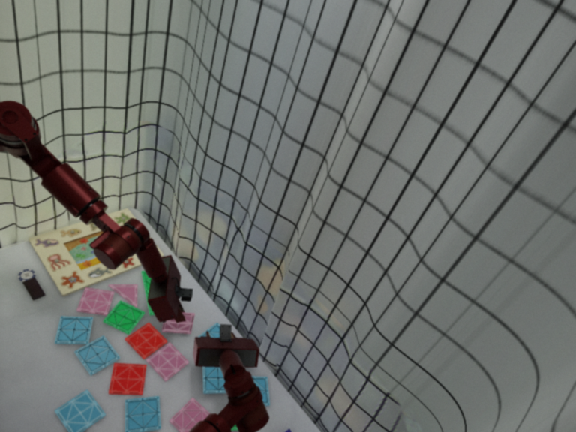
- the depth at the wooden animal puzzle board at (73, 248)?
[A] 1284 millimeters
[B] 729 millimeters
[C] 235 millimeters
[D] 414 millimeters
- [A]
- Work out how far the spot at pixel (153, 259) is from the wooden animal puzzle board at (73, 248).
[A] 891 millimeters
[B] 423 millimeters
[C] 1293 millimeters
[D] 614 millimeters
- [B]
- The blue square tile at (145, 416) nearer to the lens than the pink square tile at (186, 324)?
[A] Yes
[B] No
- [A]
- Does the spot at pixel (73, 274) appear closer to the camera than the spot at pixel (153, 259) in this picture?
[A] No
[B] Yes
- [A]
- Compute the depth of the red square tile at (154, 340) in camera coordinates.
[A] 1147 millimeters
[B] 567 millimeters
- [A]
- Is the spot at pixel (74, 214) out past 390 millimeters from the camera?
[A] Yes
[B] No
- [A]
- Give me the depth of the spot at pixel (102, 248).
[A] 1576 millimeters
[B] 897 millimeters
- [B]
